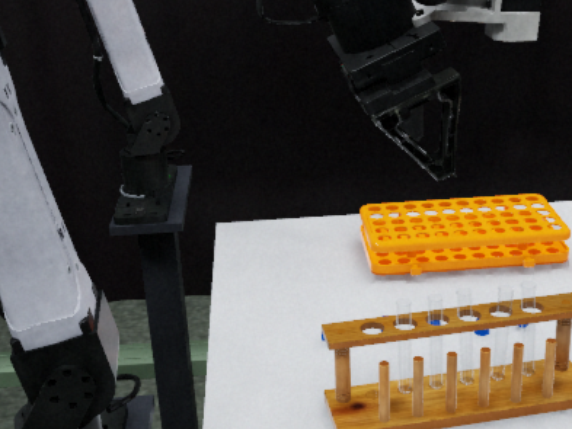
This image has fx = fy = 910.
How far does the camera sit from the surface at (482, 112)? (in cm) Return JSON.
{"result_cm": 211.5}
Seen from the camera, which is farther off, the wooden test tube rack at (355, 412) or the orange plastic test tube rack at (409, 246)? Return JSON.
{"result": "orange plastic test tube rack"}
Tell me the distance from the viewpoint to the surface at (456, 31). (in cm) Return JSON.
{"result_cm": 203.4}
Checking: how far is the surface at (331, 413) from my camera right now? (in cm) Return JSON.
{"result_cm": 80.6}
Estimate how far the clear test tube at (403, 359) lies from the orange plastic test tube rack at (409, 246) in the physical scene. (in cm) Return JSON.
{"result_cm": 25.9}
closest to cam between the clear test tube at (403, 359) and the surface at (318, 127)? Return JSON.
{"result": "clear test tube at (403, 359)"}
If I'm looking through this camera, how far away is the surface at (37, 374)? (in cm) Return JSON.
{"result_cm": 64.6}
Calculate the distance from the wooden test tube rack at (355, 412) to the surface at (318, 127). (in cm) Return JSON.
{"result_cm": 140.7}
